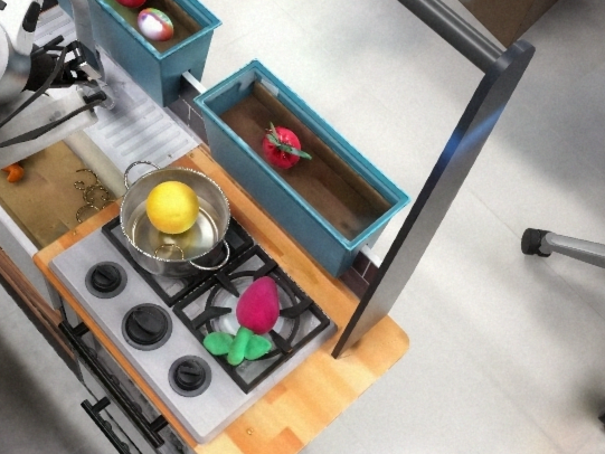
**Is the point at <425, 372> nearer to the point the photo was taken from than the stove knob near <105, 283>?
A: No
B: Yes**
A

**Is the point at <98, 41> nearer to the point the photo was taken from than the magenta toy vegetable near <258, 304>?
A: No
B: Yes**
A

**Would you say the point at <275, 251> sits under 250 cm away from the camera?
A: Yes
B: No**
A

